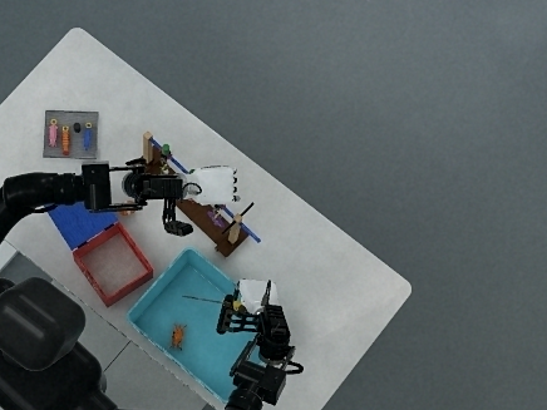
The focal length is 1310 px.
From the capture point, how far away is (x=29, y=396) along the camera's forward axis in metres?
2.584

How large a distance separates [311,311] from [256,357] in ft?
0.573

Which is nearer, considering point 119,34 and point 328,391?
point 328,391

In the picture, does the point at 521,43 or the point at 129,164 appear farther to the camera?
the point at 521,43

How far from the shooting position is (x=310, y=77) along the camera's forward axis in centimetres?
408.0

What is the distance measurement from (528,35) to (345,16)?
59.2cm

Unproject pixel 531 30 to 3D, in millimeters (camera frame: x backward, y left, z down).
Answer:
(-4197, -825, -558)

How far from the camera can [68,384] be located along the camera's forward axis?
8.518 feet

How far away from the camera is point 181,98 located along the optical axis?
4.020 m

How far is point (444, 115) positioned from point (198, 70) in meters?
0.777

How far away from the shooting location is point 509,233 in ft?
13.105

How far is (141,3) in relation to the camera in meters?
4.098

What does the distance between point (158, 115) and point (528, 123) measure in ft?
4.577

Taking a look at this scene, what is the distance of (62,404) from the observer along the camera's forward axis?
2591mm

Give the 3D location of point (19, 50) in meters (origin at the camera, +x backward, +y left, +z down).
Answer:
(-4.015, 0.776, -0.471)

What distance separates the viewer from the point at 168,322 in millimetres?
3075
